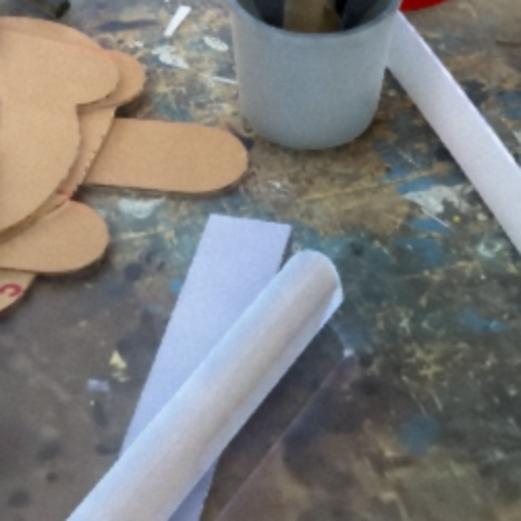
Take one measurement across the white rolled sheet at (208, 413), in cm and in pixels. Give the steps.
Real size ≈ 3.8 cm
Endpoints: (180, 389), (234, 435)
Size in the image = √((234 − 180)² + (435 − 389)²) = 71 px
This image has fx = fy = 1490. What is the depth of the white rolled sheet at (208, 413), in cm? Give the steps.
Distance from the camera = focal length × real size ÷ size in the image = 1490 × 3.8 ÷ 71 = 79.7 cm
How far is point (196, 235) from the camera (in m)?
0.959
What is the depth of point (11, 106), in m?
1.046
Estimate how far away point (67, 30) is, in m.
1.119
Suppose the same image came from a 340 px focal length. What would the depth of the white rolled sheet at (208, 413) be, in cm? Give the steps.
Distance from the camera = focal length × real size ÷ size in the image = 340 × 3.8 ÷ 71 = 18.2 cm
